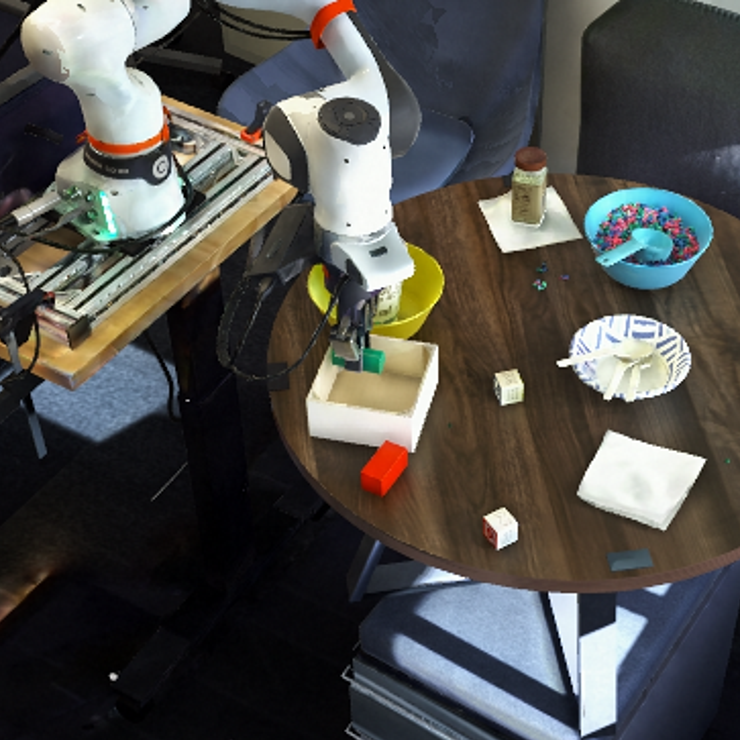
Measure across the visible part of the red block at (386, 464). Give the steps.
Real span ≈ 6.7 cm
Edges: (366, 491), (400, 446)
Span in the image = √((400 − 366)² + (491 − 446)²) = 56 px
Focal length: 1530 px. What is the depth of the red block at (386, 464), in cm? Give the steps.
Distance from the camera = focal length × real span / span in the image = 1530 × 6.7 / 56 = 183.1 cm
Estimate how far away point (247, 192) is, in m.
2.42
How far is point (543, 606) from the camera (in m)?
2.25
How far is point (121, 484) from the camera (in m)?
3.21
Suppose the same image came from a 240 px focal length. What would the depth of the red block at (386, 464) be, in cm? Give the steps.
Distance from the camera = focal length × real span / span in the image = 240 × 6.7 / 56 = 28.7 cm
